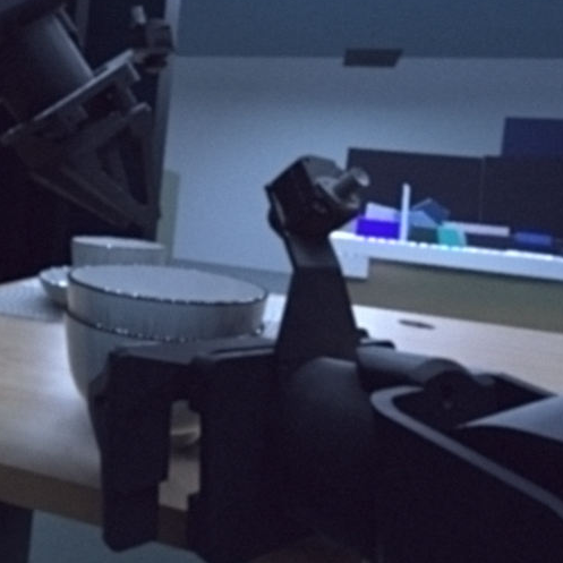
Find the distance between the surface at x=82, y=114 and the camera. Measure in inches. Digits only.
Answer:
9.3
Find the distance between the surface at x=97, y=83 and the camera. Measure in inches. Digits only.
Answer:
9.4
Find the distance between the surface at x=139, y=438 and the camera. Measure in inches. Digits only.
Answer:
6.6
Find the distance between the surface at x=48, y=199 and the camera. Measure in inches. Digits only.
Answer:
61.4
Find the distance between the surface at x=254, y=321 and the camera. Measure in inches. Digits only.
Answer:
10.1
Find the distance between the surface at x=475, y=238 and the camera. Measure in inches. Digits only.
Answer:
83.7
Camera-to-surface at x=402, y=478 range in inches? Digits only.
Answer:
5.1
